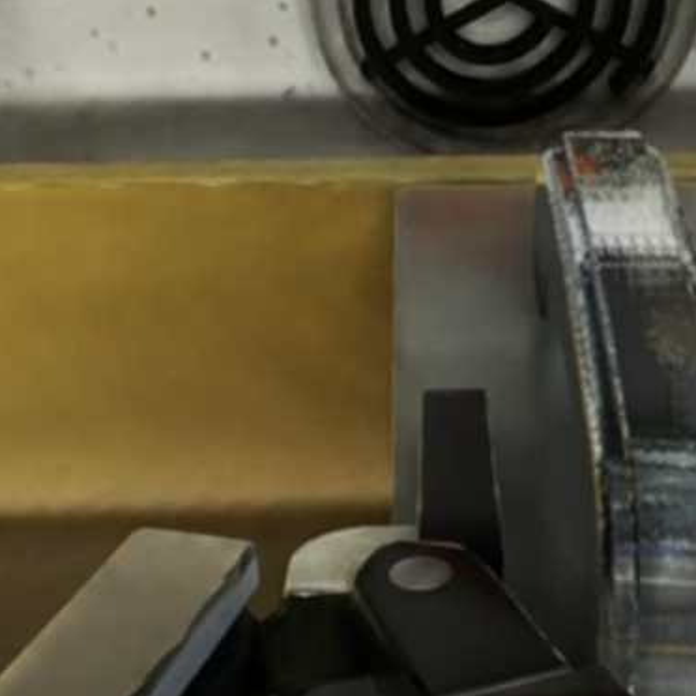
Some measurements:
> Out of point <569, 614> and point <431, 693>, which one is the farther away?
Point <569, 614>
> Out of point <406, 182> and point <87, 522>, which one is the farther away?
Point <87, 522>
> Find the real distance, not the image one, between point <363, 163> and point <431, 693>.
18.9 cm
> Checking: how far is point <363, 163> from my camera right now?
28.5 cm
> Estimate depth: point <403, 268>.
25.8 cm
